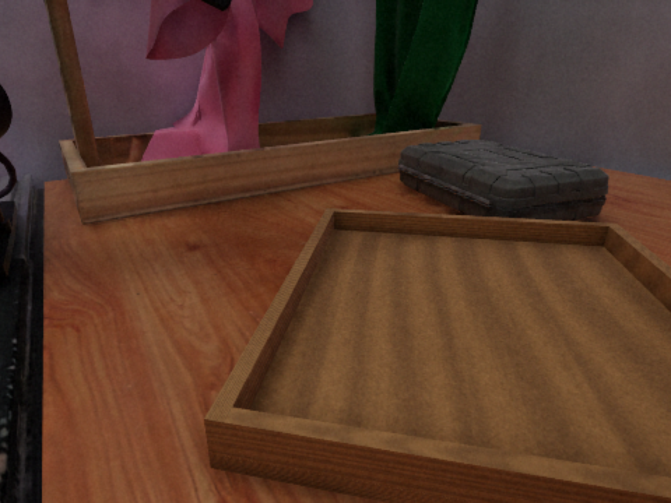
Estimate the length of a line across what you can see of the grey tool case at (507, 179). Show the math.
Physical size ≈ 20.9 cm
Edge pixels: (399, 174), (607, 184)
Apparent size = √((607 − 399)² + (184 − 174)²) = 208 px
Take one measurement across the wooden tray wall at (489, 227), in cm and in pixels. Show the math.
Physical size ≈ 21.4 cm
Edge pixels: (334, 220), (606, 234)
Apparent size = √((606 − 334)² + (234 − 220)²) = 272 px
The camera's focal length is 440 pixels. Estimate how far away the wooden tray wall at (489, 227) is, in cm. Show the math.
Distance from the camera = focal length × physical size / apparent size = 440 × 21.4 / 272 = 34.6 cm
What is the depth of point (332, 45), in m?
0.83
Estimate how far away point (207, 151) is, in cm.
64.8
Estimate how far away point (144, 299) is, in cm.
29.9
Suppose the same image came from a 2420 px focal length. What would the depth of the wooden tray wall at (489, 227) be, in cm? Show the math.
Distance from the camera = focal length × physical size / apparent size = 2420 × 21.4 / 272 = 190.4 cm
